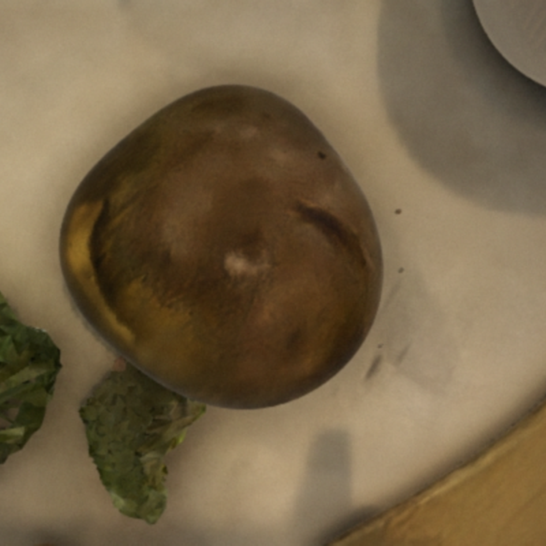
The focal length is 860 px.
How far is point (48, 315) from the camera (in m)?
0.20
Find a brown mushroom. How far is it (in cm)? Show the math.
Position in the image: (184, 257)
Edges: (126, 135), (333, 376)
Size in pixels = sqrt((333 - 126)^2 + (376 - 135)^2) = 318 px
Actual size: about 5.8 cm
Depth = focal length * actual size / size in pixels = 860 * 5.8 / 318 = 15.7 cm
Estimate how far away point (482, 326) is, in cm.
19.2
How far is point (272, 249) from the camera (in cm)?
14.4
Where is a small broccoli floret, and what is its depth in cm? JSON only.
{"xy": [122, 430], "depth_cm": 17.4}
